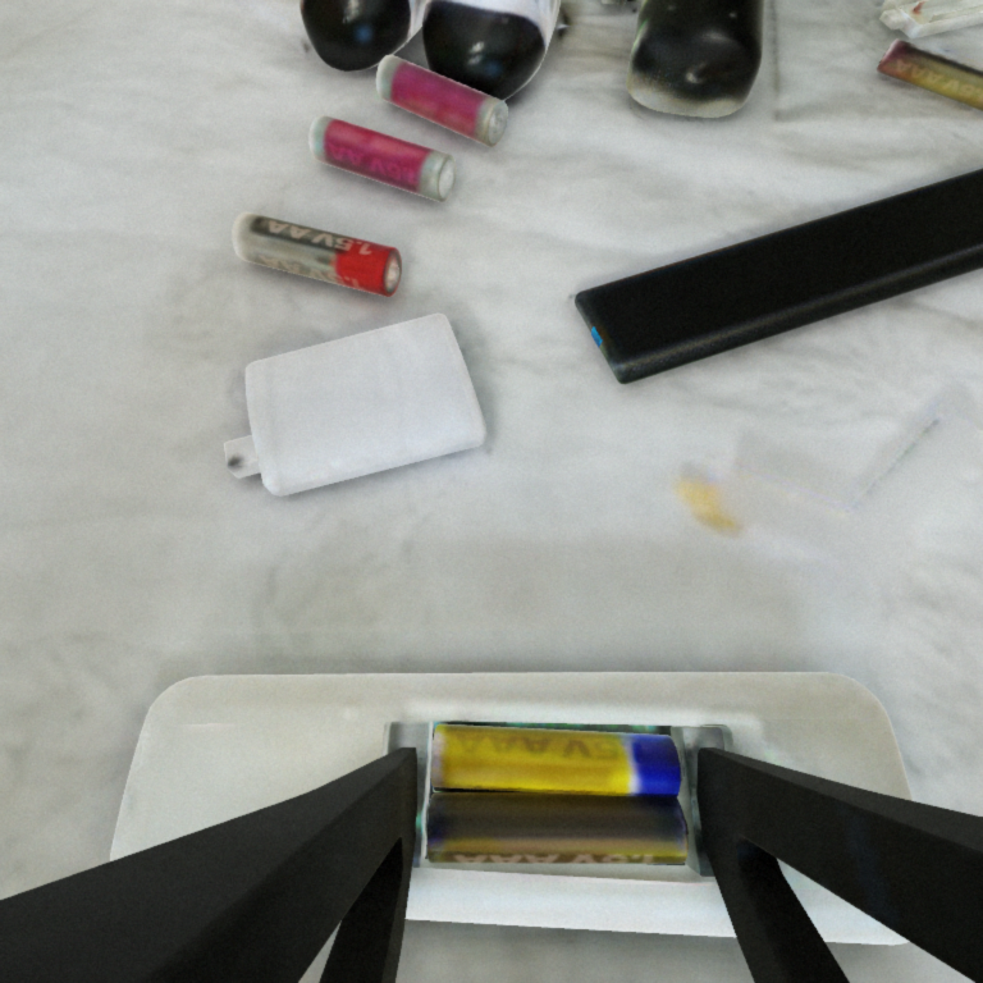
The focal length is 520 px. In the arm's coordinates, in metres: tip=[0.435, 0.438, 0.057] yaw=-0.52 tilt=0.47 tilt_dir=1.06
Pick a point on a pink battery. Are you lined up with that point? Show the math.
Pink battery: pixel (364, 150)
Spot straight below the gripper: (553, 780)
Gap right in the picture ≈ -0.052 m
Gap up in the picture ≈ 0.180 m
Picture right, in the arm's axes = (cos(yaw), sin(yaw)) = (cos(-0.52), sin(-0.52)) = (0.868, -0.497)
Picture up, in the arm's axes = (-sin(yaw), cos(yaw)) = (0.497, 0.868)
Move = gap right · picture right + gap up · picture up = -0.052 · (0.868, -0.497) + 0.180 · (0.497, 0.868) = (0.044, 0.182) m
New position = tip + move = (0.435, 0.438) + (0.044, 0.182) = (0.479, 0.620) m
Distance to move = √(0.044² + 0.182²) = 0.187 m
Lined up (within 0.02 m)? 0.187 ≥ 0.02, so no
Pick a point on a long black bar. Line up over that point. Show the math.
Long black bar: pixel (798, 261)
Spot straight below the gripper: (553, 780)
Gap right in the picture ≈ 0.081 m
Gap up in the picture ≈ 0.135 m
Picture right, in the arm's axes = (cos(yaw), sin(yaw)) = (cos(-0.52), sin(-0.52)) = (0.868, -0.497)
Picture up, in the arm's axes = (-sin(yaw), cos(yaw)) = (0.497, 0.868)
Move = gap right · picture right + gap up · picture up = 0.081 · (0.868, -0.497) + 0.135 · (0.497, 0.868) = (0.137, 0.077) m
New position = tip + move = (0.435, 0.438) + (0.137, 0.077) = (0.572, 0.515) m
Distance to move = √(0.137² + 0.077²) = 0.157 m
Already lined up (within 0.02 m)? 0.157 ≥ 0.02, so no
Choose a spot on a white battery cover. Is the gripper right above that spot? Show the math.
White battery cover: pixel (316, 439)
Spot straight below the gripper: (553, 780)
Gap right in the picture ≈ -0.054 m
Gap up in the picture ≈ 0.074 m
Picture right, in the arm's axes = (cos(yaw), sin(yaw)) = (cos(-0.52), sin(-0.52)) = (0.868, -0.497)
Picture up, in the arm's axes = (-sin(yaw), cos(yaw)) = (0.497, 0.868)
Move = gap right · picture right + gap up · picture up = -0.054 · (0.868, -0.497) + 0.074 · (0.497, 0.868) = (-0.010, 0.091) m
New position = tip + move = (0.435, 0.438) + (-0.010, 0.091) = (0.425, 0.529) m
Distance to move = √((-0.010)² + 0.091²) = 0.092 m
Lined up (within 0.02 m)? 0.092 ≥ 0.02, so no
